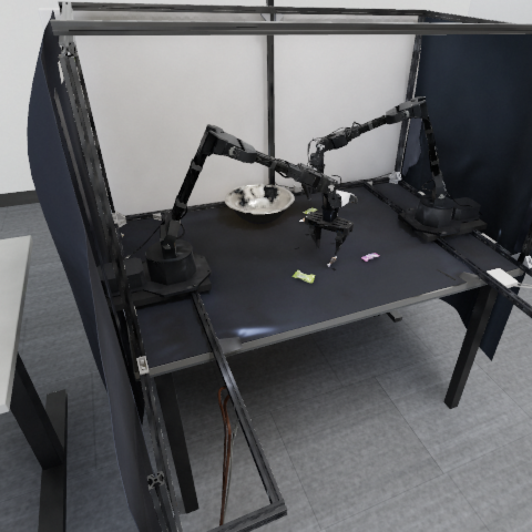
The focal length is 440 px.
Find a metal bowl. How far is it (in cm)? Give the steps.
Location: (249, 205)
Edges: (226, 203), (292, 203)
Span in pixels = 292 - 226 = 66 px
Actual span ~ 23.4 cm
Distance from the camera = focal length * actual span / span in pixels = 440 * 23.4 / 66 = 156.0 cm
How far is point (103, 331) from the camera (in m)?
0.717
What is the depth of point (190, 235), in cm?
150.3
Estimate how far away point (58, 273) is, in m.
2.521
